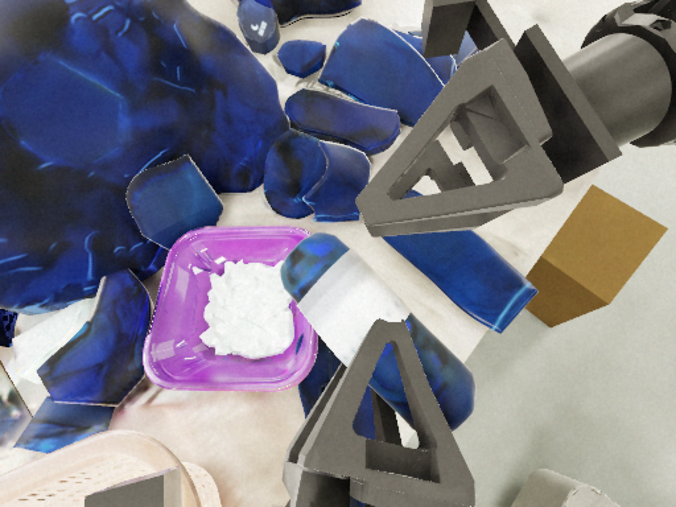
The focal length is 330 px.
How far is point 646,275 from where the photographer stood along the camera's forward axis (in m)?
1.105

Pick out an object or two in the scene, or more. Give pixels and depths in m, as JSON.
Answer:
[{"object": "banded roll", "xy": [312, 273], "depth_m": 0.178}, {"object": "dark blue cloth", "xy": [123, 329], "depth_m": 0.369}]

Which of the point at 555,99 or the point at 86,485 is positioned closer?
the point at 555,99

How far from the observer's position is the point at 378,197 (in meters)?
0.152

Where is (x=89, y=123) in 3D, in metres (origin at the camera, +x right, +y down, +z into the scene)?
(-0.278, -0.145, 0.364)

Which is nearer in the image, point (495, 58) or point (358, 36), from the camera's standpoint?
point (495, 58)

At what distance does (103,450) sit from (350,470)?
23.7 cm

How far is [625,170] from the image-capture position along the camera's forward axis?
50.24 inches

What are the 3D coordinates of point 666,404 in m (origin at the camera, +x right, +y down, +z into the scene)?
(0.954, 0.440, 0.948)

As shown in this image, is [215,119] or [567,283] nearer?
[215,119]

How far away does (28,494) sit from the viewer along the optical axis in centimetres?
26.1

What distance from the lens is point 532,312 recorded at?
3.517 feet

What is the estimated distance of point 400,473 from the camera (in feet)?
0.417

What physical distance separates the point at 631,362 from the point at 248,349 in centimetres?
120.5

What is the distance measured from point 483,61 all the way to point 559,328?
3.882ft

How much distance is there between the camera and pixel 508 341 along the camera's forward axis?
1056 mm

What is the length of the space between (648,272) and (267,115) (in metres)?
1.343

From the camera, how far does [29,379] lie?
38.4cm
